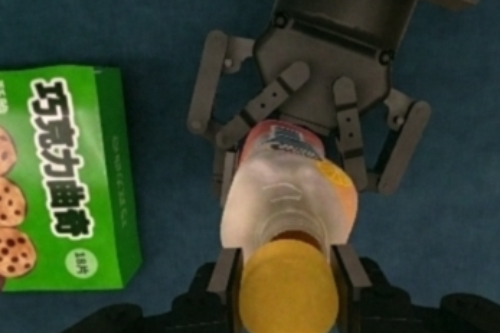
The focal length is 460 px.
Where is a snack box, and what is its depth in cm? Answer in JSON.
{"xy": [52, 175], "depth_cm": 33.2}
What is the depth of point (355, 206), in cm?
21.3
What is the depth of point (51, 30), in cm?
35.4
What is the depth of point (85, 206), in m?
0.339
